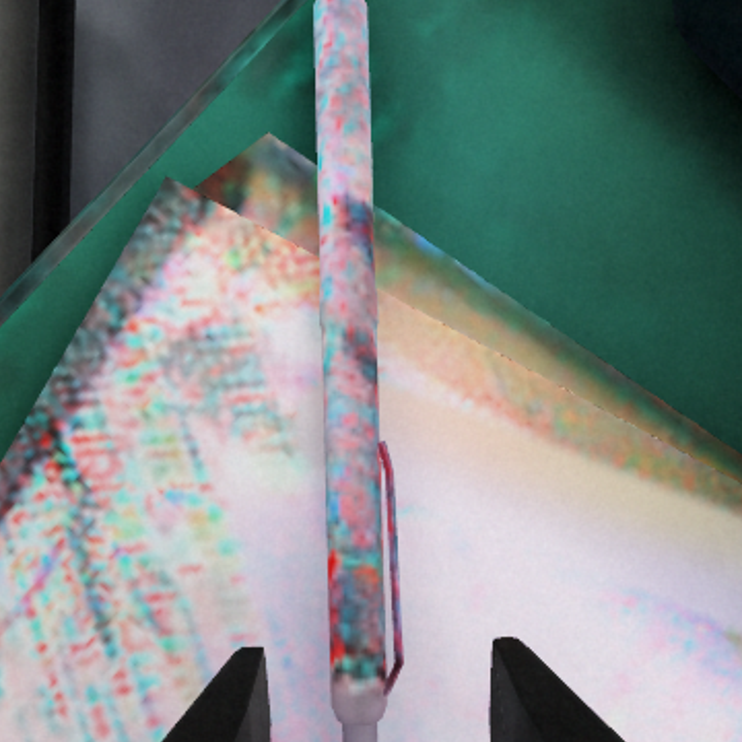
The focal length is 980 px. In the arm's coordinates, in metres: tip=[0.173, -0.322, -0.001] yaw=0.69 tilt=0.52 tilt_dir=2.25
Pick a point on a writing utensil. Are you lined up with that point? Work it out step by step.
Writing utensil: pixel (347, 615)
Going straight down, the gripper lands at: (373, 639)
Error right in the image ≈ -0.004 m
Error up in the image ≈ 0.003 m
Image right, in the arm's axes = (cos(yaw), sin(yaw)) = (cos(0.69), sin(0.69)) = (0.771, 0.637)
Image up, in the arm's axes = (-sin(yaw), cos(yaw)) = (-0.637, 0.771)
Move = error right * image right + error up * image up = -0.004 * (0.771, 0.637) + 0.003 * (-0.637, 0.771) = (-0.005, 0.000) m
Goal = tip + move = (0.173, -0.322) + (-0.005, 0.000) = (0.168, -0.322) m
Length of the move = sqrt((-0.005)^2 + 0.000^2) = 0.005 m
Lined up (within 0.02 m)? 0.005 < 0.02, so yes
